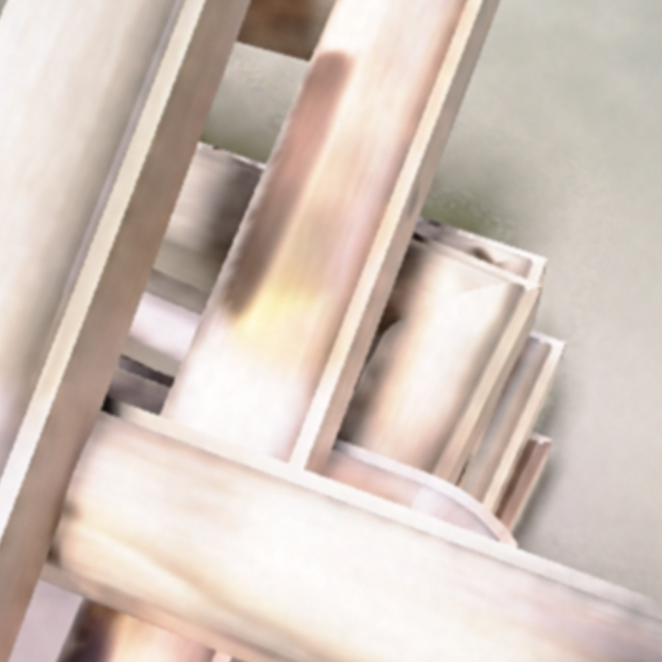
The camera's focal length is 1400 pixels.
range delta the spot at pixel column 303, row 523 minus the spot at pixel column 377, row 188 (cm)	-7.9
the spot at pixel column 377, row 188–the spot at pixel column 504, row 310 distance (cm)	8.5
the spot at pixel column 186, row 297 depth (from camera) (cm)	51.1
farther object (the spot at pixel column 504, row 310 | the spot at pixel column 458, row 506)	spot at pixel column 504, row 310
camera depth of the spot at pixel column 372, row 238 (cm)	32.6
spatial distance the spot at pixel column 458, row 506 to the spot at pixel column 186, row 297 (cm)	20.2
